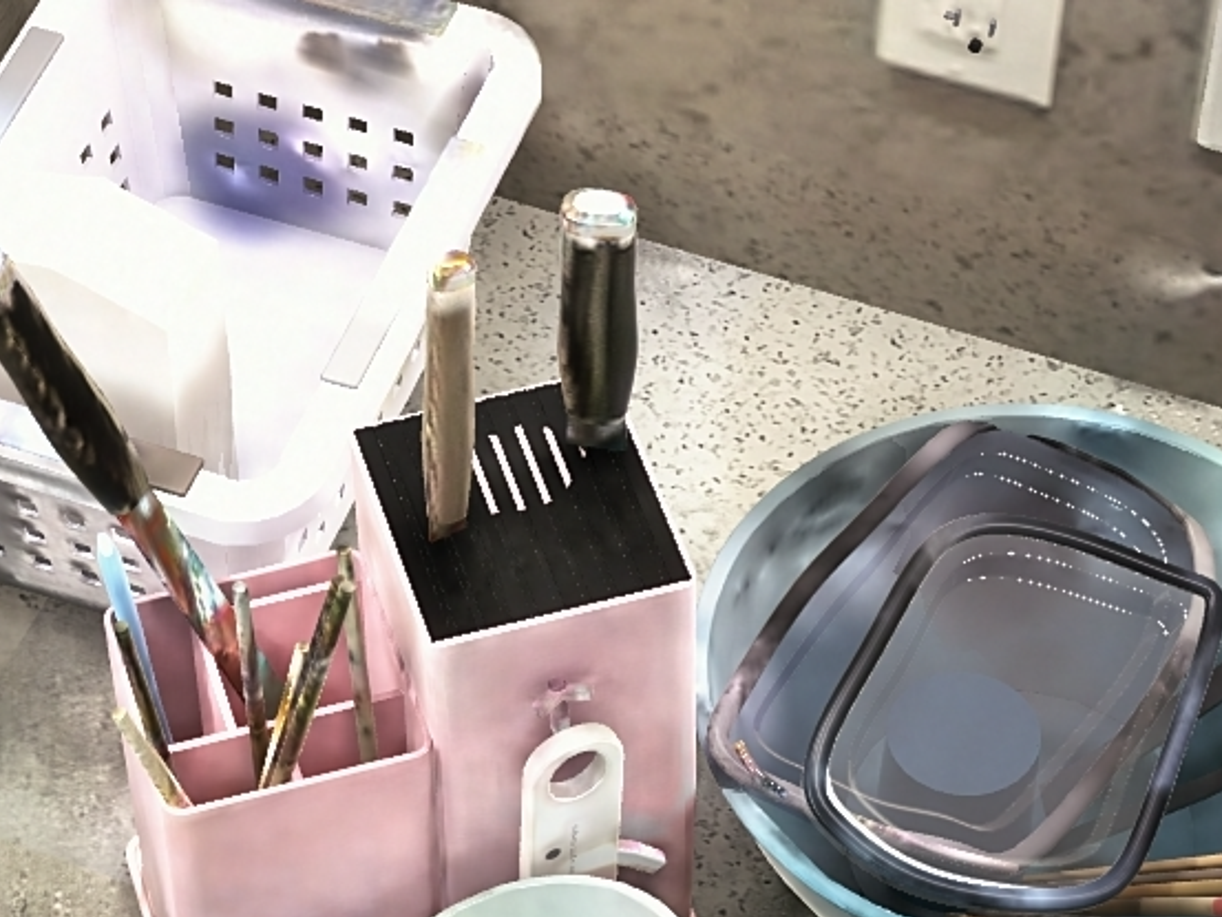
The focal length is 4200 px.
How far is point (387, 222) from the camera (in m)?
1.85
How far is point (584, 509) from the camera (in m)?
1.47
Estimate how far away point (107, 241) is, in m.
1.65
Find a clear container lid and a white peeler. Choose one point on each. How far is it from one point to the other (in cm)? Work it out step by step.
Clear container lid: pixel (1022, 734), depth ≈ 154.8 cm
White peeler: pixel (564, 820), depth ≈ 150.6 cm
Offset in the image plane ≈ 17.4 cm
Depth offset = 154.8 - 150.6 = 4.2 cm
Total distance = √(offset in the image plane² + depth offset²) = √(17.4² + 4.2²) = 17.9 cm
